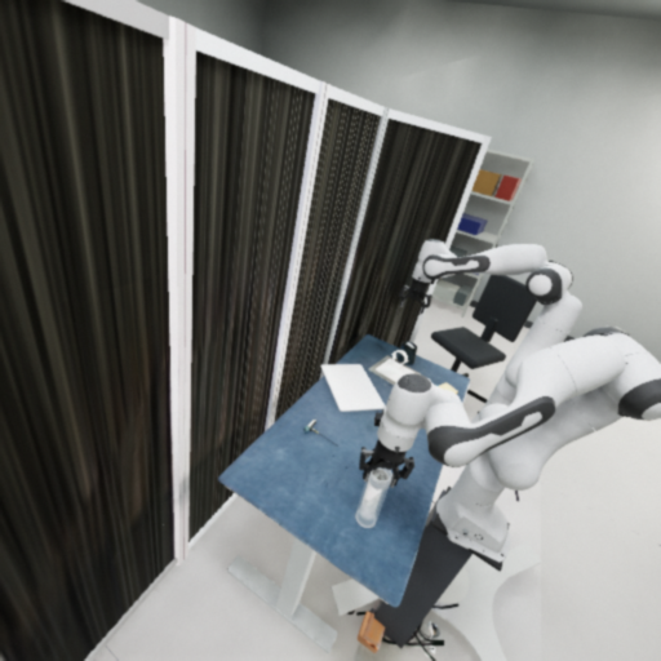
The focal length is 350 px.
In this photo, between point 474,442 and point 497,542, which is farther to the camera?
point 497,542

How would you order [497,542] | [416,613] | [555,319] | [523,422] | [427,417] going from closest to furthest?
1. [523,422]
2. [427,417]
3. [497,542]
4. [555,319]
5. [416,613]

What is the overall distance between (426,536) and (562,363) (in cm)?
72.9

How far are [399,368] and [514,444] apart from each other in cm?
85.6

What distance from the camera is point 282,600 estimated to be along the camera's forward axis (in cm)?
134.1

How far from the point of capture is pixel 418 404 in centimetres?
75.3

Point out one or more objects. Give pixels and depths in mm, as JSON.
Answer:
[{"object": "clear jar", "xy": [367, 515], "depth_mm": 977}, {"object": "white laptop", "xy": [351, 389], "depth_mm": 1518}]

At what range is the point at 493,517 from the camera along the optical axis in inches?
39.82

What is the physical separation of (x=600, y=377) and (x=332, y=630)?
136.5cm

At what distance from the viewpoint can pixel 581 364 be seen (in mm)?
687

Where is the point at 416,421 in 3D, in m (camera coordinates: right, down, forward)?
(0.189, 0.200, 0.777)

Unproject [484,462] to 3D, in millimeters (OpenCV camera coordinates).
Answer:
(429, 368, 982)

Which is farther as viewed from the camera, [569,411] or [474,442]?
[569,411]

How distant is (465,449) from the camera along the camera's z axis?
0.696m

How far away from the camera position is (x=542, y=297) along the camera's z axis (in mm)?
1156

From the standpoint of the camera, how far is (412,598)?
1.246 metres

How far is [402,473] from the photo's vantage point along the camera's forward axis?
36.02 inches

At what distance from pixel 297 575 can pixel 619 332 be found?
1.207m
